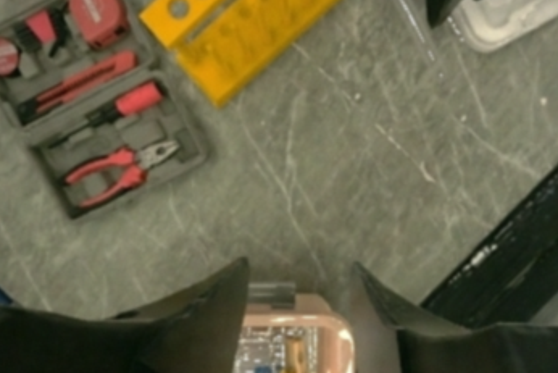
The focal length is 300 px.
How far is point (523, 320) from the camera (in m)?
0.416
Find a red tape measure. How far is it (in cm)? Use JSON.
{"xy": [97, 16], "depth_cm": 35.1}
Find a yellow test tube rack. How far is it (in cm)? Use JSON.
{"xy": [226, 70], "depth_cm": 35.1}
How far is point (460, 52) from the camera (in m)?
0.388
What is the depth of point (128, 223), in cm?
40.2
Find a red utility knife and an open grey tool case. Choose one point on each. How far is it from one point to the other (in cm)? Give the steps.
Red utility knife: at (26, 108), depth ~ 36.8 cm
Open grey tool case: at (28, 2), depth ~ 35.2 cm
Gap across the image ~ 11.9 cm
Depth gap = 36.8 - 35.2 = 1.6 cm
Distance = sqrt(gap across the image**2 + depth gap**2) = sqrt(11.9**2 + 1.6**2) = 12.0 cm
